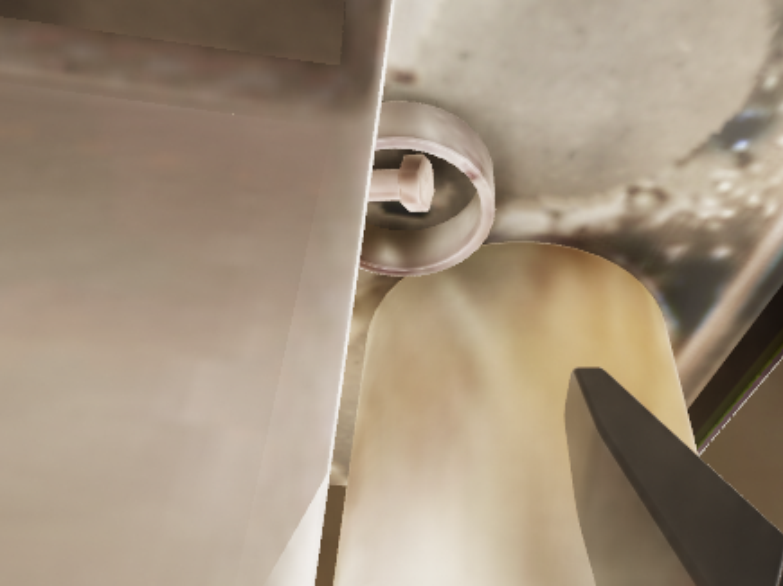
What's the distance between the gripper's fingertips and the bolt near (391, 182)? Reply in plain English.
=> The distance from the fingertips to the bolt near (391, 182) is 4.8 centimetres.
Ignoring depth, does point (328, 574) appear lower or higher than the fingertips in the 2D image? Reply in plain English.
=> Point (328, 574) is lower in the 2D image.
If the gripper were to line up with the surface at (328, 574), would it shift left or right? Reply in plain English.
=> Relative to the end effector, the surface at (328, 574) falls on the left.
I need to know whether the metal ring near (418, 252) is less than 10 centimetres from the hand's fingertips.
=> Yes.
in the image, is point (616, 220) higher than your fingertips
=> Yes.
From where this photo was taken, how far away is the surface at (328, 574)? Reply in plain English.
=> Along the camera's viewing axis, the surface at (328, 574) is 31.1 centimetres out.
